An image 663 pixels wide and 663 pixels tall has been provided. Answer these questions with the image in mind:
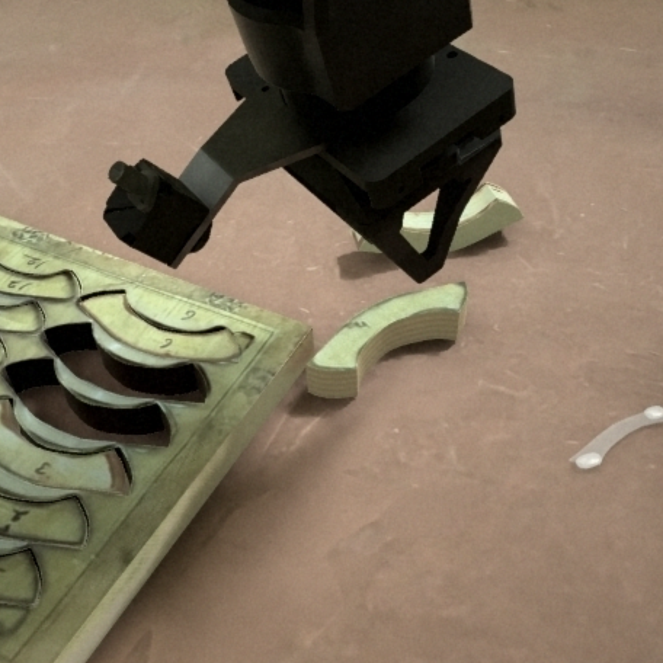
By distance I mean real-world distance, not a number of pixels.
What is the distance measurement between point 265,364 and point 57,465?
103 millimetres

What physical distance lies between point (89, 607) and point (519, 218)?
306mm

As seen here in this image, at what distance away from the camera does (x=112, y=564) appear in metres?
0.318

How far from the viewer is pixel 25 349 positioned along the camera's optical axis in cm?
40.3

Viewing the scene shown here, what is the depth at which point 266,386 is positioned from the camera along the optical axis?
1.248 feet

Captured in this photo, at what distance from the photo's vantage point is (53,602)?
0.308 m

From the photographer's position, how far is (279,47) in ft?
0.856

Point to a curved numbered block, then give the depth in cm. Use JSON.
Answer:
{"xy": [13, 452], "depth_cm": 35.8}

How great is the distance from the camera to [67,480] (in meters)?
0.347

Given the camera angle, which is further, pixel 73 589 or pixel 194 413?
pixel 194 413

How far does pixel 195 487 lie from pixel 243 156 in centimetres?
14.2

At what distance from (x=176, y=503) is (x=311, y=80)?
176 millimetres

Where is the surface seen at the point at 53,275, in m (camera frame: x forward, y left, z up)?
(0.442, 0.149, 0.030)

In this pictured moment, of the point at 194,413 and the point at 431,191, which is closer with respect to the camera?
the point at 431,191

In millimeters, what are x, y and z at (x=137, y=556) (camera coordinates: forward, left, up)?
(321, 75, -87)

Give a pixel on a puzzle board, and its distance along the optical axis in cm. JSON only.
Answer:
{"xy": [18, 576], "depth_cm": 31.6}

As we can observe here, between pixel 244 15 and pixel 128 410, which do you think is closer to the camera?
pixel 244 15

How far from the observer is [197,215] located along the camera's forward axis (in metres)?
0.283

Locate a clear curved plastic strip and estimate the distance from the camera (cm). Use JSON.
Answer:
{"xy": [602, 441], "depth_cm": 37.4}

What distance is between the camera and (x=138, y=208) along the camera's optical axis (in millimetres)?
272
